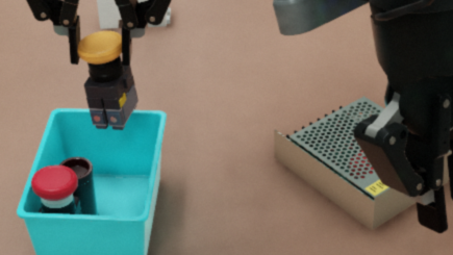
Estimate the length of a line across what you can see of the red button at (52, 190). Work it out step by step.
Actual span ≈ 3.3 cm
Edges: (35, 193), (75, 188)
Apparent span = √((75 − 35)² + (193 − 188)²) = 40 px
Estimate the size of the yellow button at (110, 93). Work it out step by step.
Actual span ≈ 8.6 cm
Edges: (98, 32), (118, 130)
Apparent span = √((118 − 98)² + (130 − 32)²) = 100 px
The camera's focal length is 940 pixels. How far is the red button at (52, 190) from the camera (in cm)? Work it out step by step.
Depth = focal length × actual span / apparent span = 940 × 3.3 / 40 = 77.5 cm
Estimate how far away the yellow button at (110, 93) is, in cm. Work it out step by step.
Depth = focal length × actual span / apparent span = 940 × 8.6 / 100 = 80.8 cm
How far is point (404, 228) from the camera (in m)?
0.832
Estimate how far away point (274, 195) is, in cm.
87.9
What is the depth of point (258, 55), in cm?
107.8
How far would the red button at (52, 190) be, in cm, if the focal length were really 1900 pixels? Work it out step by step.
Depth = focal length × actual span / apparent span = 1900 × 3.3 / 40 = 156.8 cm
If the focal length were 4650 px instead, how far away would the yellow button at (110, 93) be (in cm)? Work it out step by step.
Depth = focal length × actual span / apparent span = 4650 × 8.6 / 100 = 399.9 cm
